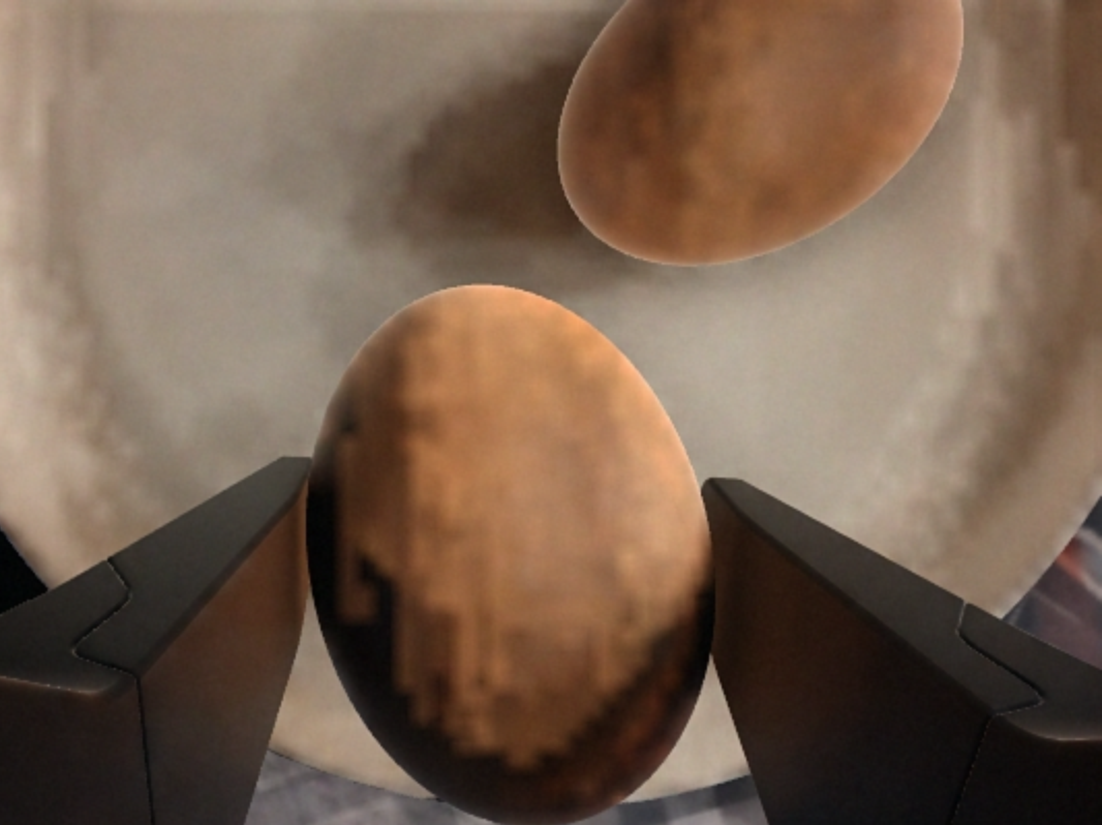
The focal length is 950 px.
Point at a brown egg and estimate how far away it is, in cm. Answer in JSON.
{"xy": [476, 590], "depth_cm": 8.4}
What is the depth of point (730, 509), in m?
0.10
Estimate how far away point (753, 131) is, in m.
0.12
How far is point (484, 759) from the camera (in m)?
0.09
